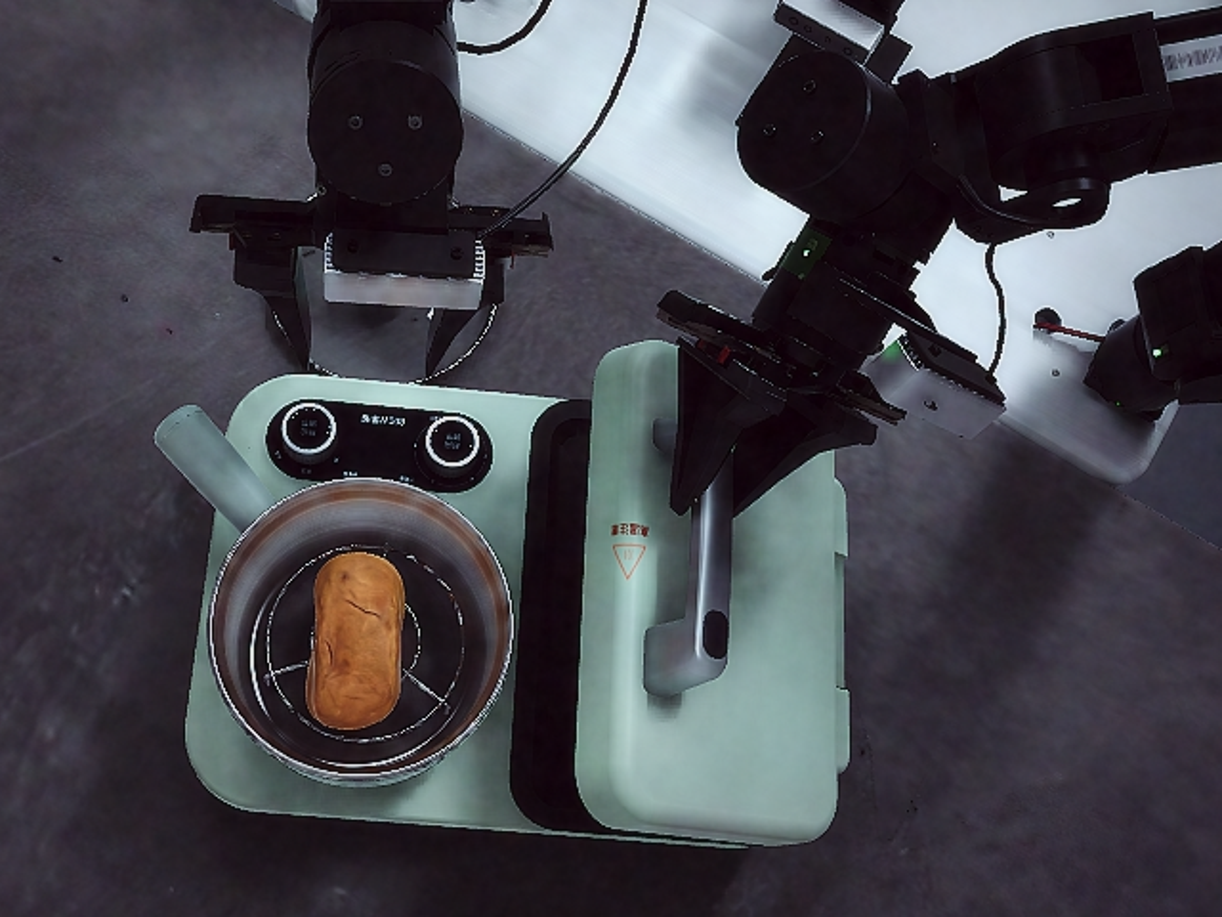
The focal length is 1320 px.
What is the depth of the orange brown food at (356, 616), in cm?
69.4
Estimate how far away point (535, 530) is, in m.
0.794
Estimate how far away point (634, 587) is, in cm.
66.3
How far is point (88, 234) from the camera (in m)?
0.890
